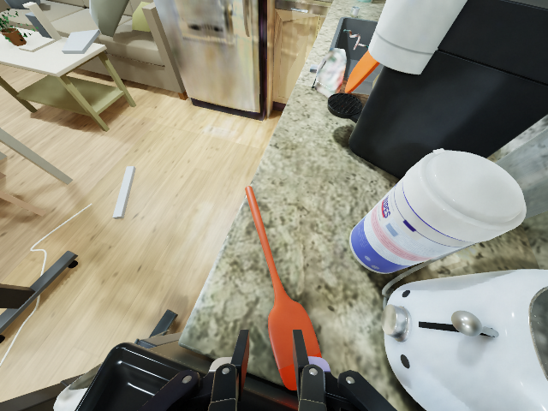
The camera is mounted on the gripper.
Prompt: So how far away from us is the red utensil at (290,311) in this picture (m)? Digits only.
Response: 0.306

Prompt: I'm wondering how far the red utensil at (290,311) is from the wipes canister at (434,215). [m] Digits only.
Response: 0.237

Prompt: Say the depth of the point at (99,211). [m] Digits only.
Response: 1.325

Prompt: Work out how far the point at (174,273) is from the camera's viewpoint. [m] Digits only.
Response: 1.141

